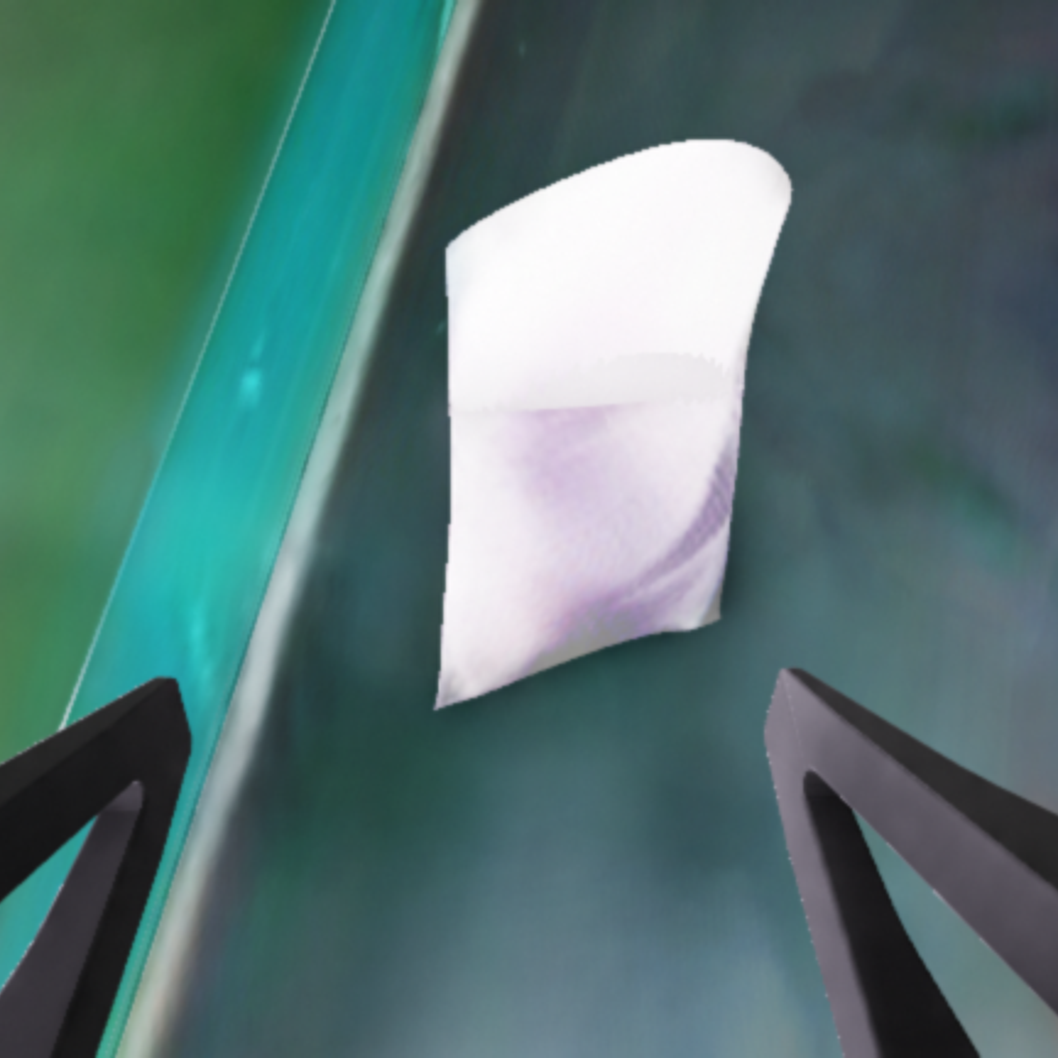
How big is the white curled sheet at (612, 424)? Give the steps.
Physical span ~ 13.4 cm
Endpoints: (607, 646), (620, 157)
Span in pixels = sqrt((620 - 607)**2 + (646 - 157)**2) = 489 px
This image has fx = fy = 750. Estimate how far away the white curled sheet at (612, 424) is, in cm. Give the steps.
Distance = focal length * physical span / span in pixels = 750 * 13.4 / 489 = 20.6 cm
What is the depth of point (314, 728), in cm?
23.4
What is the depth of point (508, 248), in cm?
19.4
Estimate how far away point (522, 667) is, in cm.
22.4
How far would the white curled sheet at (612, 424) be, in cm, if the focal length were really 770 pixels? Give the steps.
Distance = focal length * physical span / span in pixels = 770 * 13.4 / 489 = 21.1 cm
